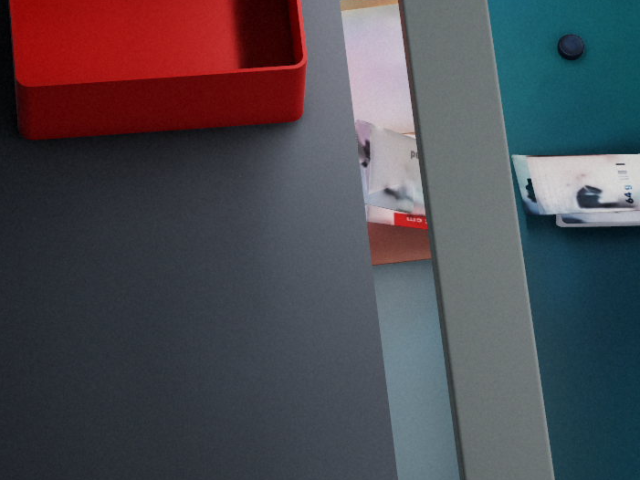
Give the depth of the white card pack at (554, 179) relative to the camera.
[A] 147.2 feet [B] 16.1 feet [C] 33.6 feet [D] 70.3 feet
B
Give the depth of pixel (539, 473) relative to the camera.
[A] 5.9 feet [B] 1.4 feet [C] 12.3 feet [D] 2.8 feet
C
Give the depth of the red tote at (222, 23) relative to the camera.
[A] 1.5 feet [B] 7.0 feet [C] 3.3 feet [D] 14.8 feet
D
